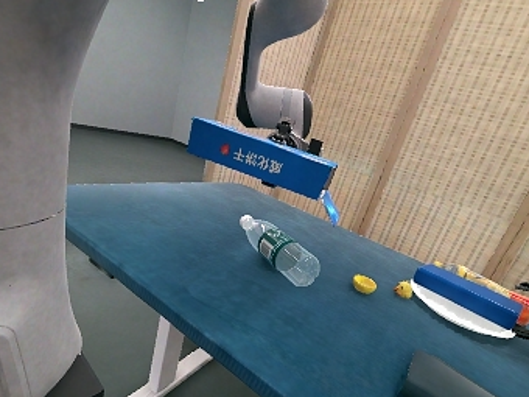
The breadth of the clear water bottle @ (259, 234) is about 0.062 m.
The estimated depth of the blue cookie box from the camera is 0.393 m.
The camera is separated from the clear water bottle @ (259, 234) by 0.556 m.
